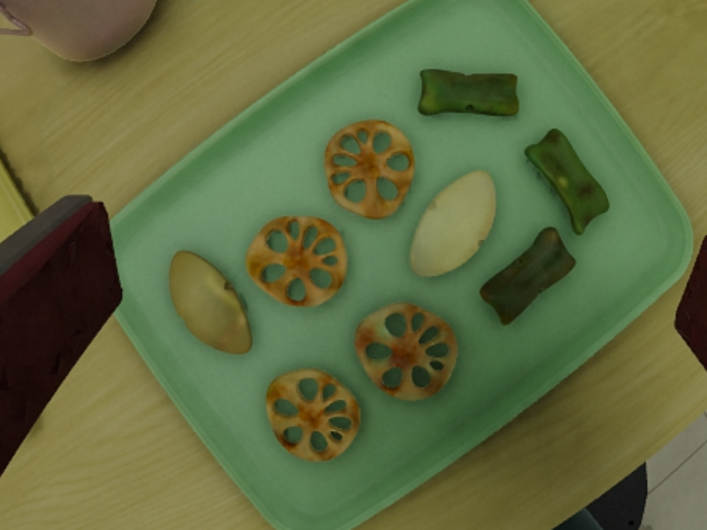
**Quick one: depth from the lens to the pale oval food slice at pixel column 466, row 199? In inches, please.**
10.3 inches

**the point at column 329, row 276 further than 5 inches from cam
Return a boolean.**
true

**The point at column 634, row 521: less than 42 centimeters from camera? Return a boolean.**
false

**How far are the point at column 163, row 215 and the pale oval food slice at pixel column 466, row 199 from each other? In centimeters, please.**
16.8 centimeters

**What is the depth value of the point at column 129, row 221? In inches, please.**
10.7 inches

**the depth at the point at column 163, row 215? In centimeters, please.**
27.8 centimeters

